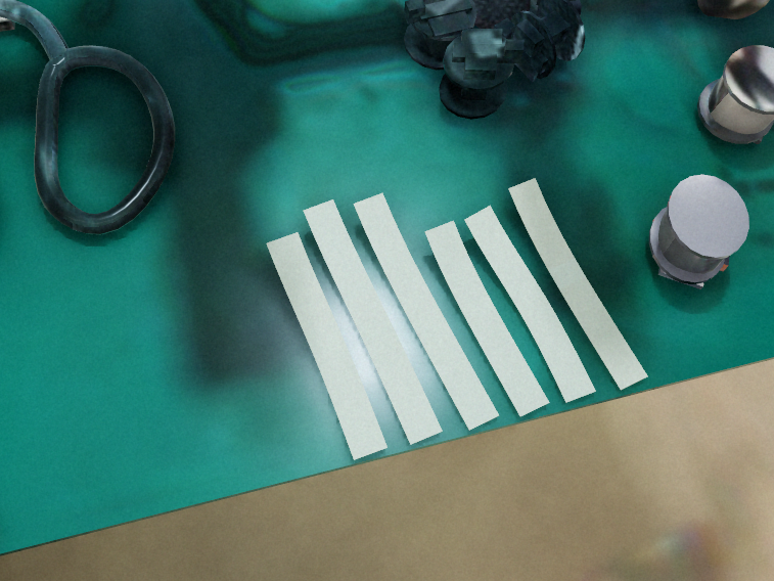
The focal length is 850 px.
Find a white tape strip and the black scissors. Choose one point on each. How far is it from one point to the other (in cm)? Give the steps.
White tape strip: pixel (554, 346), depth ≈ 31.3 cm
Black scissors: pixel (163, 157), depth ≈ 32.3 cm
Offset in the image plane ≈ 16.3 cm
Depth offset = 32.3 - 31.3 = 1.0 cm
Distance = √(offset in the image plane² + depth offset²) = √(16.3² + 1.0²) = 16.3 cm
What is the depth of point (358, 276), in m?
0.315
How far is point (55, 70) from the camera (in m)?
0.335
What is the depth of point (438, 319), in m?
0.313
